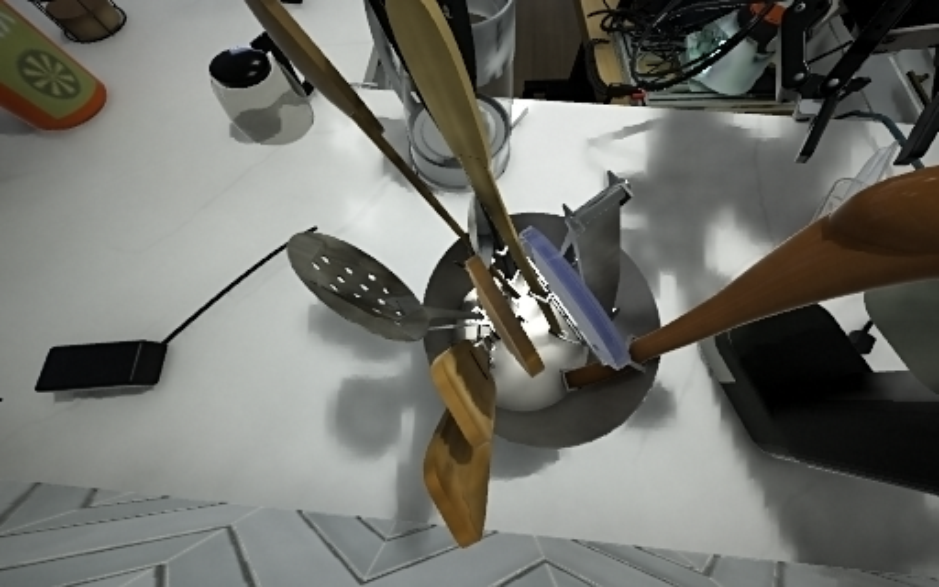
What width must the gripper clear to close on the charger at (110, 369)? It measures about 0.054 meters.
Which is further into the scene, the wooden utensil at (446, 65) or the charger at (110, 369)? I'd go with the charger.
